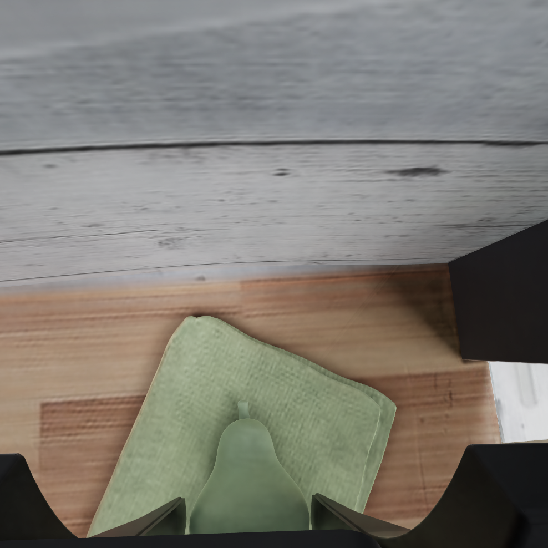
Is the surface at column 509, row 495 nearer than 30 mm to the camera or not? -> No
quick q: the surface at column 84, row 394 under 290 mm from the cam? -> Yes
The surface at column 95, row 498 is how far from the camera? In mm, please. -> 170
Say the depth of the surface at column 300, row 519. In mm, please. -> 136
depth check: the surface at column 181, row 515 vs the surface at column 148, row 294, which is farther -> surface at column 148, row 294
What's the distance from my viewpoint to the surface at column 242, row 531? In mm, please. -> 126
